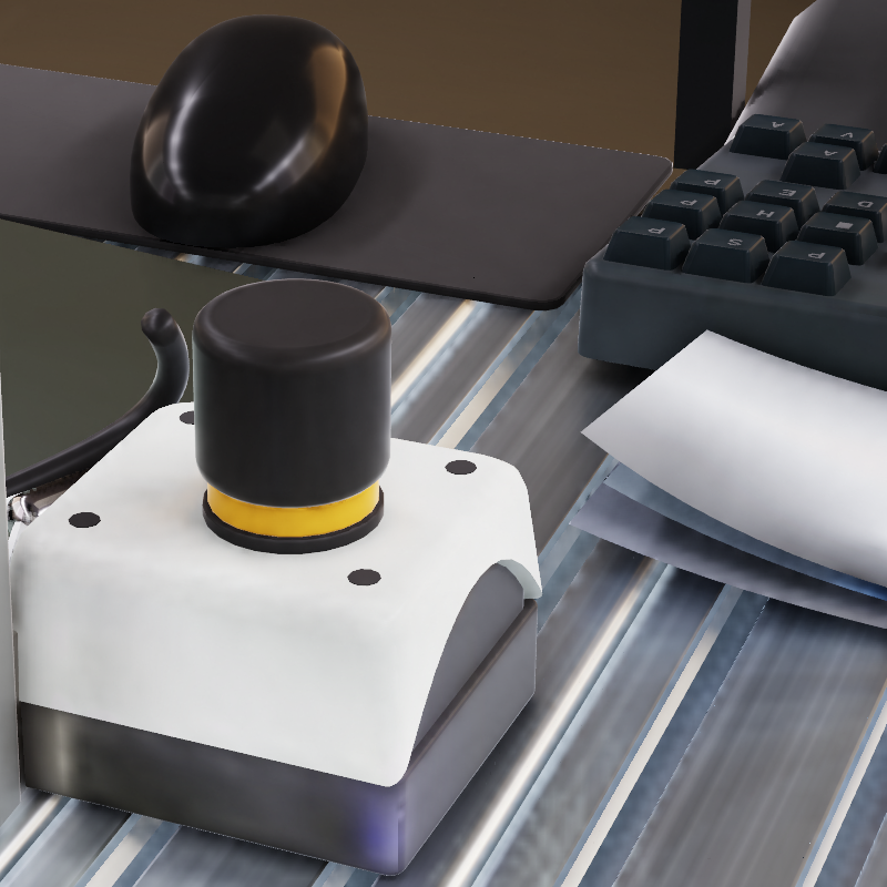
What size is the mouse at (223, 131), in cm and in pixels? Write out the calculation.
Physical size ~ 6.6 cm
Edge pixels: (136, 131), (367, 131)
Apparent size = 367 - 136 = 231 px
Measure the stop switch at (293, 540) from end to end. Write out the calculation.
Physical size ~ 10.3 cm
Edge pixels: (221, 834), (355, 288)
Apparent size = sqrt((355 - 221)**2 + (834 - 288)**2) = 562 px
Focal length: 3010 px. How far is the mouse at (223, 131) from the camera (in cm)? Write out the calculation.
Depth = focal length * physical size / apparent size = 3010 * 6.6 / 231 = 86.0 cm
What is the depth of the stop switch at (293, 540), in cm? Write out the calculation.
Depth = focal length * physical size / apparent size = 3010 * 10.3 / 562 = 55.2 cm
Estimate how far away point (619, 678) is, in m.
0.598
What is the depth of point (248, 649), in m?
0.532
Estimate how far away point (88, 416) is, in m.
0.678
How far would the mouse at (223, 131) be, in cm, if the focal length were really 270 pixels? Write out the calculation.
Depth = focal length * physical size / apparent size = 270 * 6.6 / 231 = 7.7 cm
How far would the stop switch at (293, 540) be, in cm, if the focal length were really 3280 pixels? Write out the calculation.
Depth = focal length * physical size / apparent size = 3280 * 10.3 / 562 = 60.1 cm
